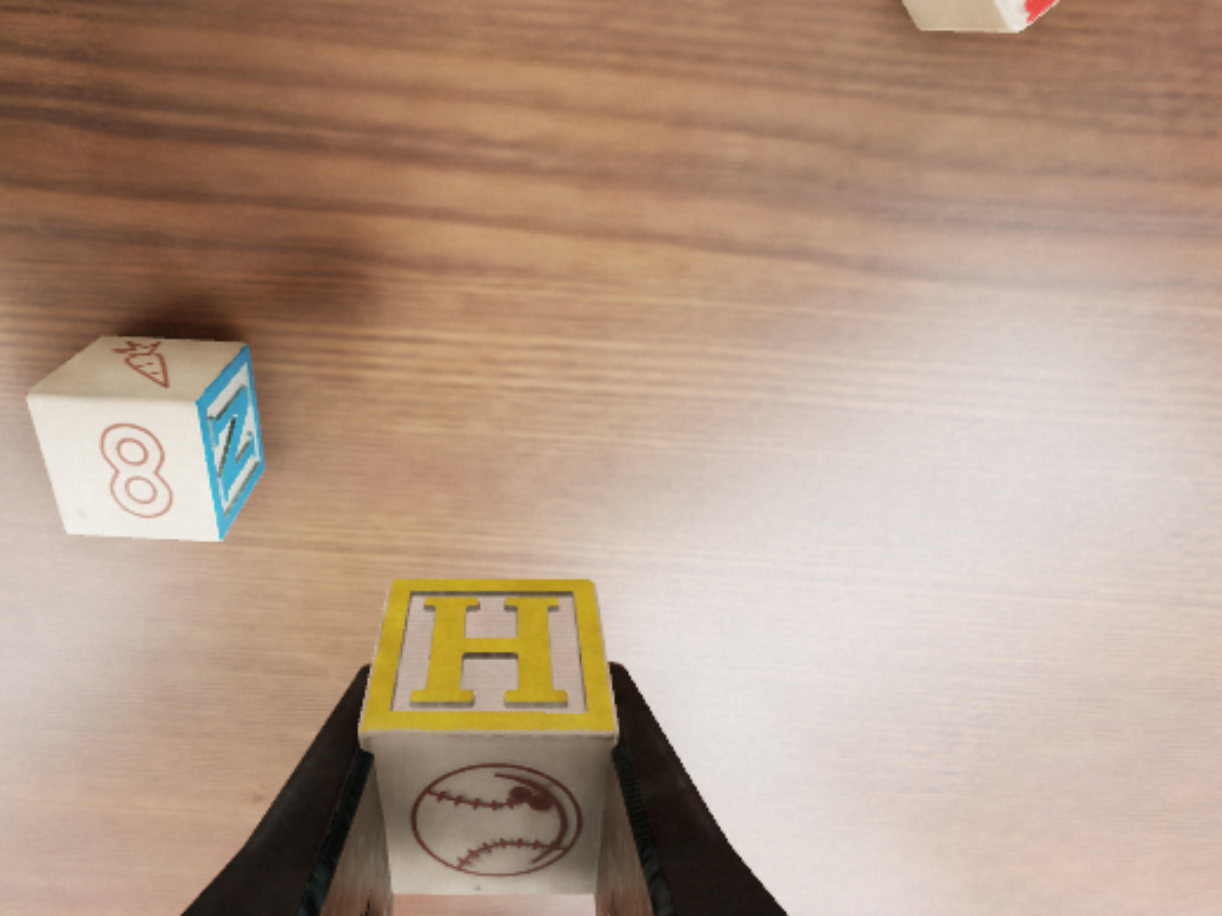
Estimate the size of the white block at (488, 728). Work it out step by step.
True span: about 4.1 cm
Endpoints: (488, 579), (488, 894)
Span in pixels = 894 - 579 = 315 px
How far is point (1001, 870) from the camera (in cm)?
24.4
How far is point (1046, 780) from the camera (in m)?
0.223
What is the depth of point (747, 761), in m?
0.222
